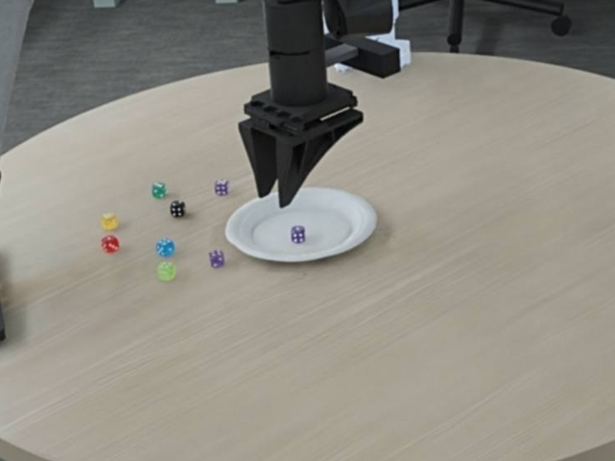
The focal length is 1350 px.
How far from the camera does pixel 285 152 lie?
131.5 cm

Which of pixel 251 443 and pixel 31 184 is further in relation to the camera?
pixel 31 184

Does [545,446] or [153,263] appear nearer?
[545,446]

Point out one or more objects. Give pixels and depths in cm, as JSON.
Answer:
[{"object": "white plate", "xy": [353, 219], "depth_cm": 142.4}]

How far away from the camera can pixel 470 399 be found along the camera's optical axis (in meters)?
1.136

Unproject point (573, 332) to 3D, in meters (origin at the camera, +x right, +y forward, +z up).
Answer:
(0.239, 1.211, -0.092)

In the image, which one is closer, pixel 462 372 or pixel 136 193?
pixel 462 372

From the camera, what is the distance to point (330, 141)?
53.39 inches

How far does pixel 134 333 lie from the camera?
127.3 centimetres

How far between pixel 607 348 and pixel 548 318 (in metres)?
0.071

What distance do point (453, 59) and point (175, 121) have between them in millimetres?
388

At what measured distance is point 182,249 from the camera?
55.46 inches

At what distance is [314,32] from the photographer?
4.251 ft

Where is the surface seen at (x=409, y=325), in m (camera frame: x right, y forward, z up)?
(0.094, 1.244, -0.088)

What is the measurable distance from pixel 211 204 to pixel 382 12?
31.9cm

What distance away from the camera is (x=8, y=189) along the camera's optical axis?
156.9cm

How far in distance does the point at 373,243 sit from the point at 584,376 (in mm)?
310

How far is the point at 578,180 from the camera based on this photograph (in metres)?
1.470
